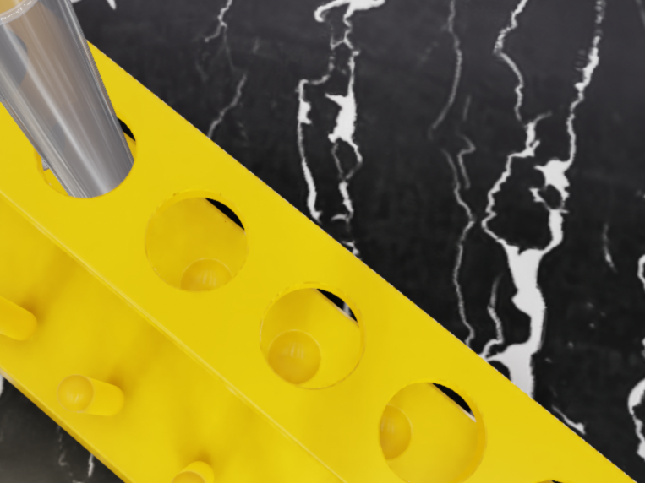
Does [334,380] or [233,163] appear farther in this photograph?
[334,380]

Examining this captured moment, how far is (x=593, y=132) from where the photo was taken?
345 mm

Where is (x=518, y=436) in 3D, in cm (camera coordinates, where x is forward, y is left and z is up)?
(23.7, -4.0, -4.0)

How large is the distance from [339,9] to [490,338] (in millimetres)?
110

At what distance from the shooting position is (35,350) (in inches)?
12.12

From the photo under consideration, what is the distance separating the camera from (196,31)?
0.341 metres

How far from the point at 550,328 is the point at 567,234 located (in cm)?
2.9

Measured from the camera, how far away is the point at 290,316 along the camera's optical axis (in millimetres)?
315

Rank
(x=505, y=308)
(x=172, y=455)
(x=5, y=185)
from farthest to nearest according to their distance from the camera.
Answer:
(x=505, y=308)
(x=172, y=455)
(x=5, y=185)

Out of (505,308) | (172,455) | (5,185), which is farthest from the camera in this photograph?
(505,308)

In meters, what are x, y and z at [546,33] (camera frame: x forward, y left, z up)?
(0.349, -0.069, 0.065)

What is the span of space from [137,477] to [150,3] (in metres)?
0.144

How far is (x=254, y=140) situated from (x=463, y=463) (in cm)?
11.2

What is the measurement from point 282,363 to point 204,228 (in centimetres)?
4.4

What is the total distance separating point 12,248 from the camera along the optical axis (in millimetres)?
312

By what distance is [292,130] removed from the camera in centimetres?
33.8

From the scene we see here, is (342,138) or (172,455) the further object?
(342,138)

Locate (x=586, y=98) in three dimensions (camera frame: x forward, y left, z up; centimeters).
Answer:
(34.7, -8.1, 4.4)

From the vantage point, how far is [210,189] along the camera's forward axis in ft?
0.789

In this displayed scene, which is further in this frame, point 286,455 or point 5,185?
point 286,455

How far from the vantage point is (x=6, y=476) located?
315 millimetres

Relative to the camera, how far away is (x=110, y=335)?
1.017 feet

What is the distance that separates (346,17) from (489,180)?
6.7 centimetres
